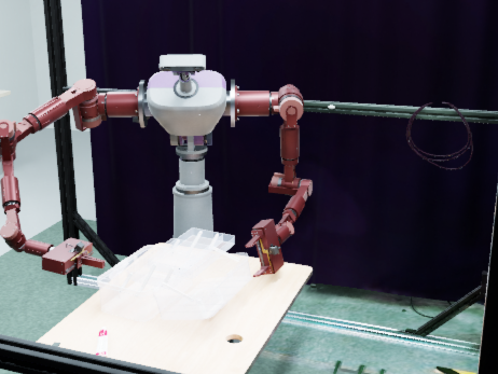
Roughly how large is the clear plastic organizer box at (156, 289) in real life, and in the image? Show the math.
Real span ≈ 48.1 cm
Opposite edges: (101, 310), (247, 255)
Span in the image = √((247 − 101)² + (310 − 255)²) = 156 px
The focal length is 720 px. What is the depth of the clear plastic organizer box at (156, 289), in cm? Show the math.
Depth = focal length × real span ÷ span in the image = 720 × 48.1 ÷ 156 = 222.0 cm
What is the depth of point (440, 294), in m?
3.410
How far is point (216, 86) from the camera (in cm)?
257.5
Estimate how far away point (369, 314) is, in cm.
339.2
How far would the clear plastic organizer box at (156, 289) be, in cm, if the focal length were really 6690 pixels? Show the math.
Depth = focal length × real span ÷ span in the image = 6690 × 48.1 ÷ 156 = 2062.8 cm
